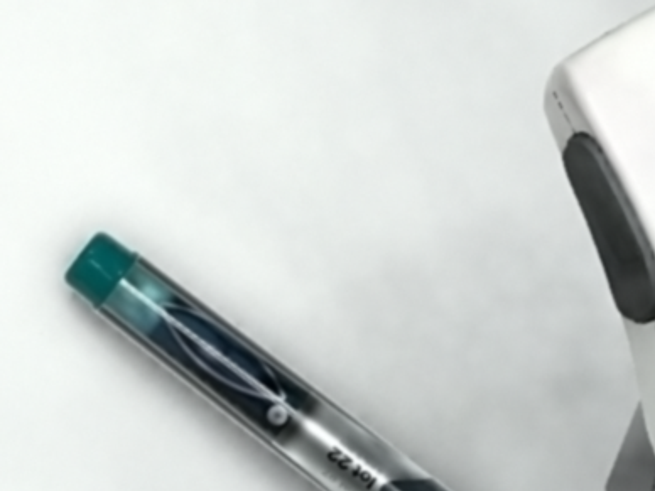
Question: Work out whether the surface at [650, 265] or the teal marker located at [225, 378] is the more distant one.
Answer: The teal marker located at [225, 378]

Question: Work out whether the surface at [654, 485] or the surface at [274, 100] is the more distant one.
Answer: The surface at [274, 100]

Question: the depth at the surface at [517, 152]? Use centimeters.
Answer: 111.5 centimeters

Question: Could you estimate how far the surface at [380, 360] is from the camera? Use centimeters.
Answer: 110.4 centimeters

Question: Please report the distance between the lens and the surface at [405, 485]. Use centimeters.
Answer: 108.3 centimeters

Question: What's the distance from my viewpoint to the surface at [154, 216]? Use centimeters.
Answer: 109.8 centimeters

